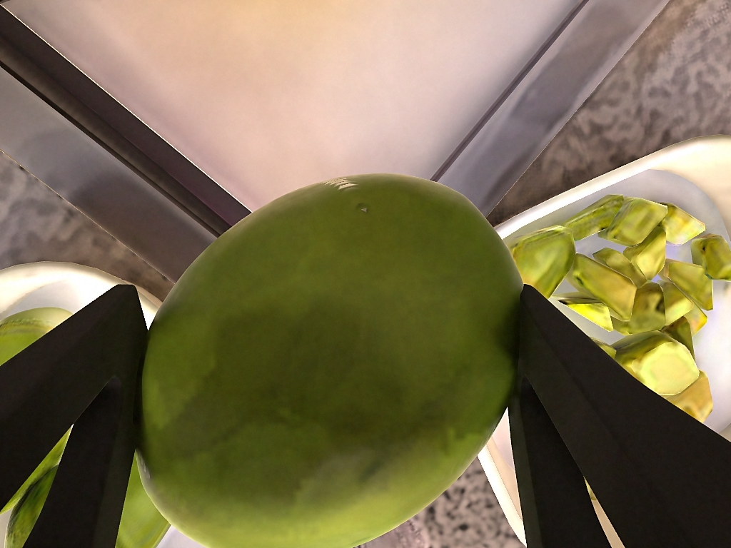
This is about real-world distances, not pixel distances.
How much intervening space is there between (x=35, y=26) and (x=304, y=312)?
225 mm

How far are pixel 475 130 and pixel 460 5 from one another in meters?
0.047

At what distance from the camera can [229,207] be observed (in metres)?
0.312

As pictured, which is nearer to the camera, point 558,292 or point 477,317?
point 477,317

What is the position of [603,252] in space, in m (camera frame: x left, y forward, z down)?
(-0.087, 0.264, -0.008)

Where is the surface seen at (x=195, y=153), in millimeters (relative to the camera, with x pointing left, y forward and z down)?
(63, 269, -45)

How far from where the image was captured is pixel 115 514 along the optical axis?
106 mm

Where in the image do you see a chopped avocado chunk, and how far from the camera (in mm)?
(580, 302), 254 mm

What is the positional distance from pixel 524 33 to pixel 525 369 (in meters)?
0.195

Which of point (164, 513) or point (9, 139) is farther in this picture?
point (9, 139)

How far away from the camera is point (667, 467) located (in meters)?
0.066

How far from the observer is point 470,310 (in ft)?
0.325

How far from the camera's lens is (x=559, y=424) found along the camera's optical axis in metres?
0.089

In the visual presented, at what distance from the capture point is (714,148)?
0.223 metres

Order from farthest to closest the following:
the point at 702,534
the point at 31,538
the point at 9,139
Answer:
the point at 9,139 → the point at 31,538 → the point at 702,534

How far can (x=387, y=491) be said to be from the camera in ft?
0.334

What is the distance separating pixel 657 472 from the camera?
6.5cm

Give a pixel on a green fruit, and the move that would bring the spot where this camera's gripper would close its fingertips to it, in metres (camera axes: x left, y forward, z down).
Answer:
(325, 330), offset (-0.001, -0.025, 0.001)

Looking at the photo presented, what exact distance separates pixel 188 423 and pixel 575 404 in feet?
0.168
